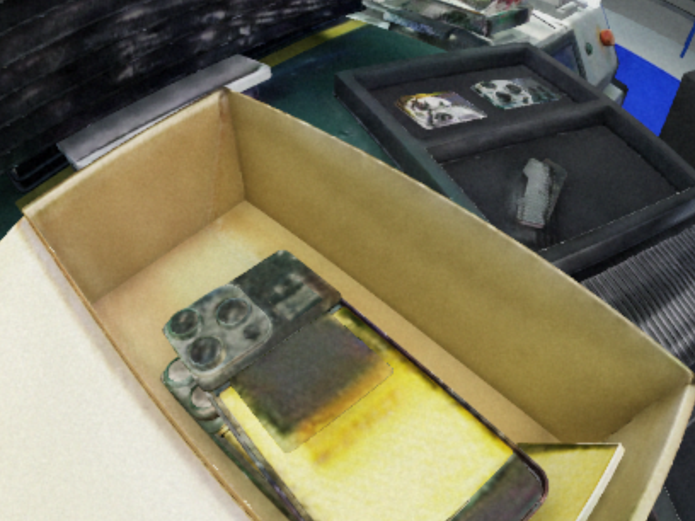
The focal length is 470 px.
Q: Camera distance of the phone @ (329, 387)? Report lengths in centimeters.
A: About 16.4 cm from the camera.
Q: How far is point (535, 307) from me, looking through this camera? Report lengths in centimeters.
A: I'd say 16.5 cm.
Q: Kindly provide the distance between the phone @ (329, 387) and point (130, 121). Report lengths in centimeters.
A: ~24.2 cm
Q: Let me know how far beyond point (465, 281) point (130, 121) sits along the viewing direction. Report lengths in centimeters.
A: 10.8 cm.
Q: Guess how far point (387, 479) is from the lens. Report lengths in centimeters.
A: Estimated at 13.8 cm.
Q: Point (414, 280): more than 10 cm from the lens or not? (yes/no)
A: yes
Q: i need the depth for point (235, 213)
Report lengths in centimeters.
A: Roughly 27.6 cm.
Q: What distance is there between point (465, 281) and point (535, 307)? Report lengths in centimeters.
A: It's about 3.2 cm.
